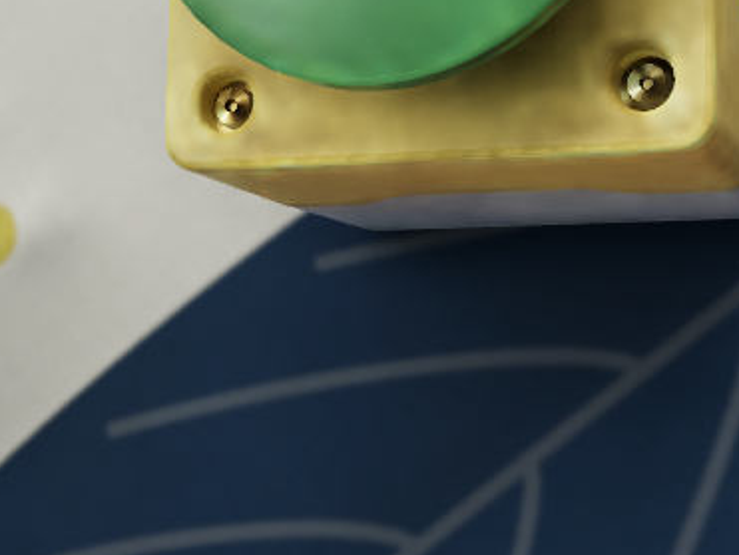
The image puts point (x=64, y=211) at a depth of 12 inches.
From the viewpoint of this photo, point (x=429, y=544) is 11 inches away.
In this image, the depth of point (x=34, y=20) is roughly 12 inches.
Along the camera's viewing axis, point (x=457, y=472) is 11 inches out.
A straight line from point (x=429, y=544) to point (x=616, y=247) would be 2 inches long.
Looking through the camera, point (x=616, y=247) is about 11 inches away.
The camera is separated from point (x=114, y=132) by 12 inches.
